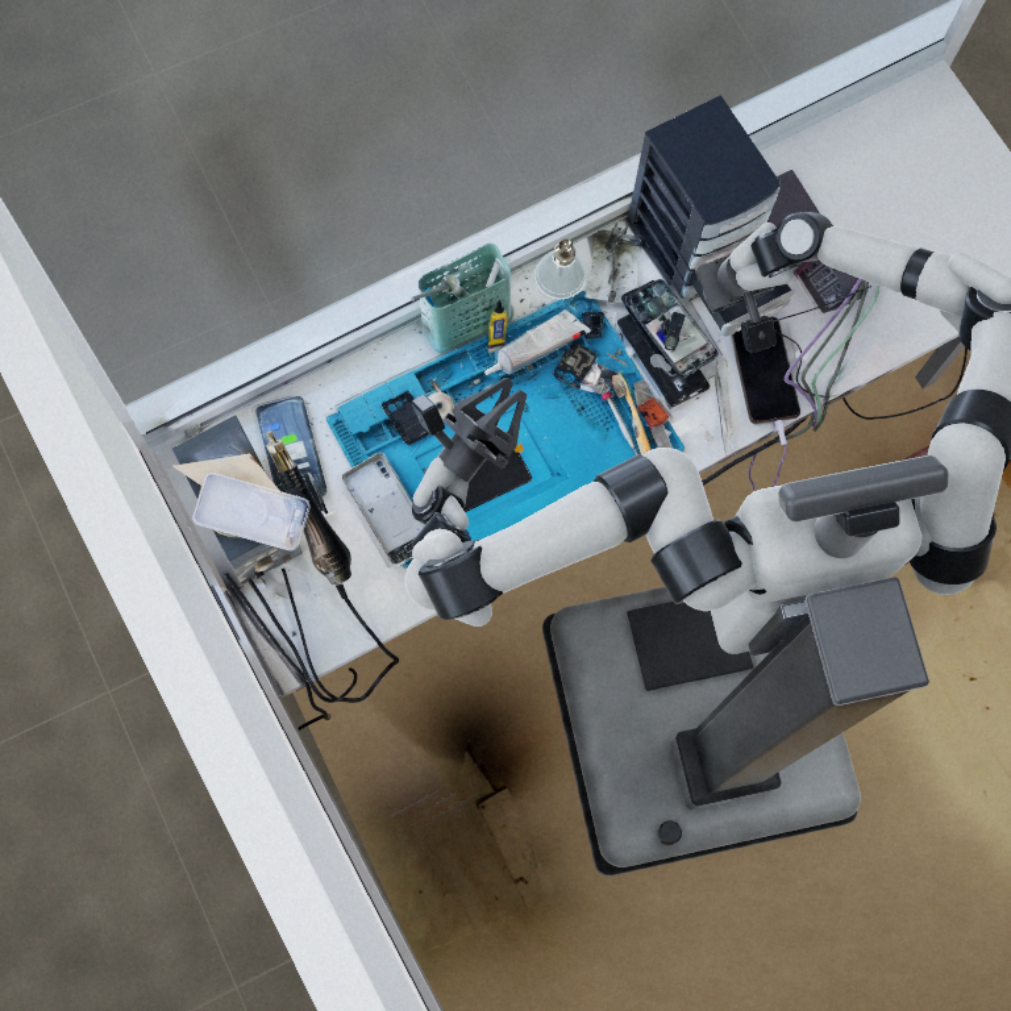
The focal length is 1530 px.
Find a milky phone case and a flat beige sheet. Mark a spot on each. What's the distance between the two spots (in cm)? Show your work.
Milky phone case: pixel (269, 511), depth ≈ 209.9 cm
Flat beige sheet: pixel (229, 465), depth ≈ 211.7 cm
Difference across the image ≈ 8.6 cm
Depth difference = 211.7 - 209.9 = 1.8 cm
Total distance = √(difference across the image² + depth difference²) = √(8.6² + 1.8²) = 8.8 cm
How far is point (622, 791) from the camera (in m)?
2.67
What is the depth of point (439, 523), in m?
2.03
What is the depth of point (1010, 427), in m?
1.70
